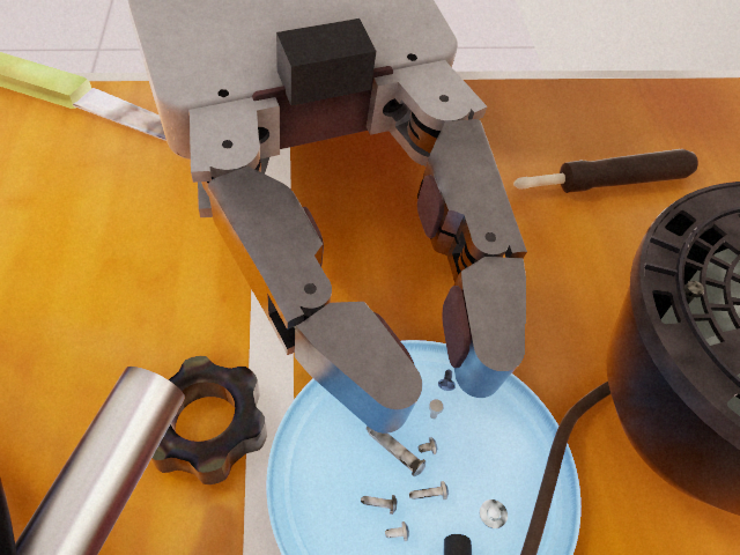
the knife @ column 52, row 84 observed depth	15.7 inches
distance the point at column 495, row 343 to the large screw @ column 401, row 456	2.4 inches
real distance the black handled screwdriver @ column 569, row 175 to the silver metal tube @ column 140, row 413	10.5 inches
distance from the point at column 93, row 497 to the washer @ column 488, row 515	5.9 inches
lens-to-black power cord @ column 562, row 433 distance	10.8 inches
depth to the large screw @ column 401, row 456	10.8 inches
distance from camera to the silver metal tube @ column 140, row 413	8.3 inches
